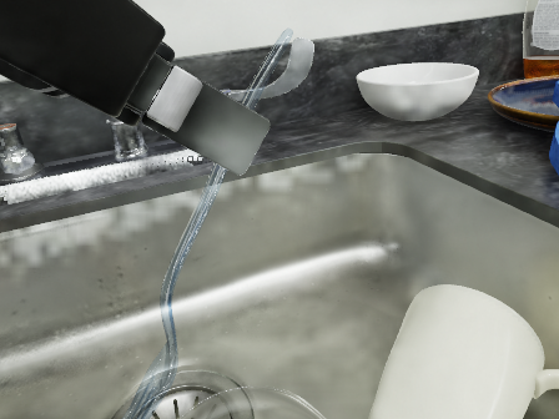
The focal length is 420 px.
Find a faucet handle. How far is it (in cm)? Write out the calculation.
Pixel: (290, 75)
Edges: (277, 95), (310, 41)
Apparent span = √((310 − 277)² + (95 − 41)²) = 63 px
Physical span ≈ 6.5 cm
Distance from the camera = focal length × physical span ÷ apparent span = 420 × 6.5 ÷ 63 = 43.3 cm
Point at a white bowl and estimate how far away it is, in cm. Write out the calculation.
Pixel: (402, 94)
Edges: (360, 91), (471, 91)
Apparent span = 471 − 360 = 111 px
Physical span ≈ 12.0 cm
Distance from the camera = focal length × physical span ÷ apparent span = 420 × 12.0 ÷ 111 = 45.4 cm
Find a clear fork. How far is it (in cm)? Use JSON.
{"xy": [155, 389], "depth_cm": 14.6}
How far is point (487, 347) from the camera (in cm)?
25.7
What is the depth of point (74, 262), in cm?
38.1
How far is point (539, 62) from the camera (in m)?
0.608
